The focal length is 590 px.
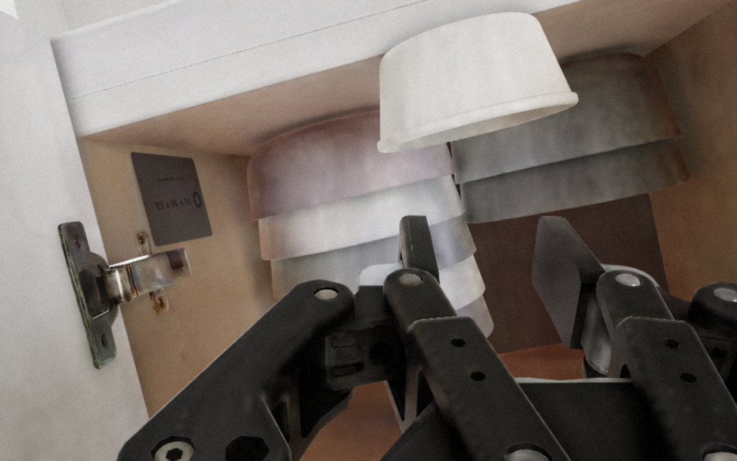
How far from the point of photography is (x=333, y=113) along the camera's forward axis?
0.41m

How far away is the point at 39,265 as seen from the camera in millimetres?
234

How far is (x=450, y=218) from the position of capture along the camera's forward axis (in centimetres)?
43.4

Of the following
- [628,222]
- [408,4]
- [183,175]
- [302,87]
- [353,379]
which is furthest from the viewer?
[628,222]

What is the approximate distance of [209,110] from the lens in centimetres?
30.4

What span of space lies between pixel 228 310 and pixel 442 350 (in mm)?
356

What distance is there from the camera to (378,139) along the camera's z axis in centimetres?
40.9

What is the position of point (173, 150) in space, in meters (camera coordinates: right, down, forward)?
(-0.133, -0.055, 0.399)

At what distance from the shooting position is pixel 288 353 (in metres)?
0.10

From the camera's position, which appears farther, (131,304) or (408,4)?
(131,304)

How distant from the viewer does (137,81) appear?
0.947 feet

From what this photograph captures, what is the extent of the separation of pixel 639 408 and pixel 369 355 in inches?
2.07

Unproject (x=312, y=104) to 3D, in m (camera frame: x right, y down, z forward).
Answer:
(-0.034, -0.076, 0.355)

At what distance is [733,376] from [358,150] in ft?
0.99

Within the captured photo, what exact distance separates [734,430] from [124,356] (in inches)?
10.63

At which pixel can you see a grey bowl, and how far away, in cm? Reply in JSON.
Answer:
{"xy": [575, 173], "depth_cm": 39.6}

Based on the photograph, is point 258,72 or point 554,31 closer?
point 258,72

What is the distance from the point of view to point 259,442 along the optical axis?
3.30 inches

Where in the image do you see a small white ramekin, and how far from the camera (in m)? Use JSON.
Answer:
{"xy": [446, 86], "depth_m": 0.237}
